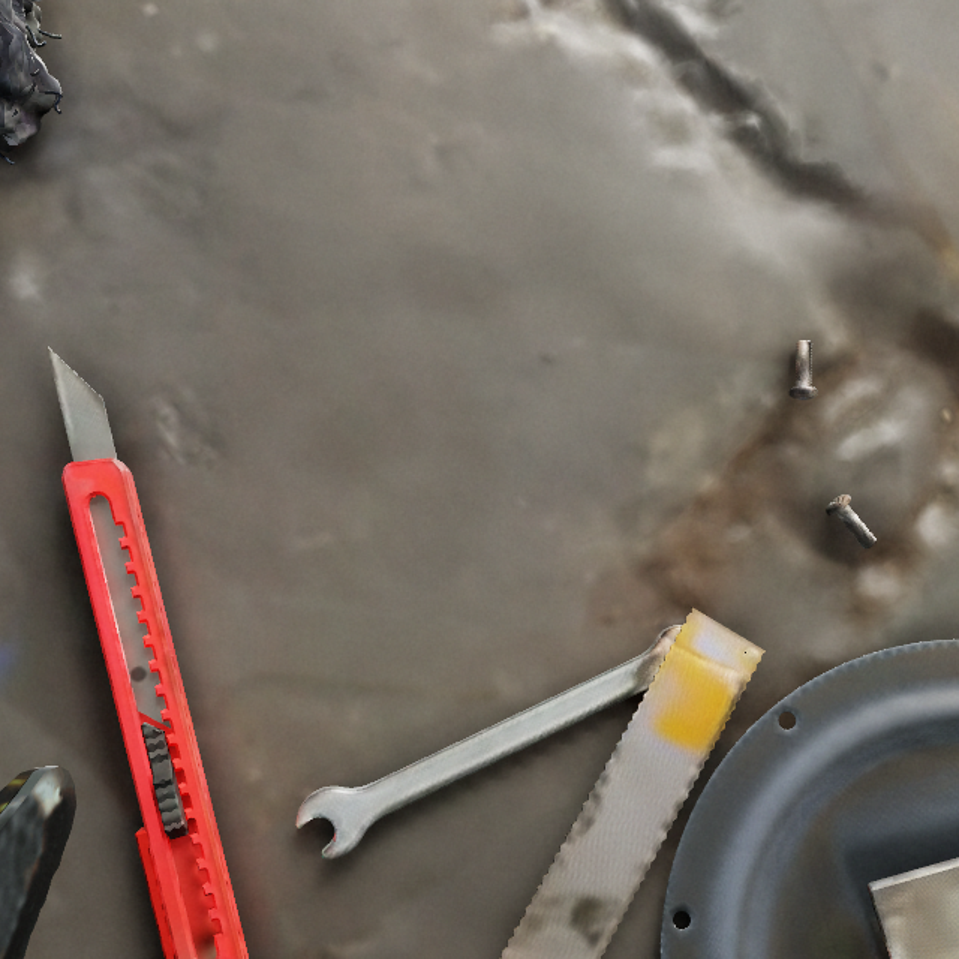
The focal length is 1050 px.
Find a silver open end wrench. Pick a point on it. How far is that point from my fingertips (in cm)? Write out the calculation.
Where the fingertips would meet: pixel (588, 690), depth ≈ 11.2 cm
Silver open end wrench: pixel (406, 781), depth ≈ 22.6 cm
Ahead = object depth - fingertip depth = 22.6 - 11.2 = 11.4 cm
Right of the fingertips ≈ -4.2 cm
Down from the fingertips ≈ 4.3 cm
Straight-line distance = √(ahead² + right² + down²) = √(11.4² + (-4.2)² + 4.3²) = 12.9 cm
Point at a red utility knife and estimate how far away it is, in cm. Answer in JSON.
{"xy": [129, 594], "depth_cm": 21.7}
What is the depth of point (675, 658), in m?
0.241
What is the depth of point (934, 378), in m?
0.271
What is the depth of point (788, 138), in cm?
26.3
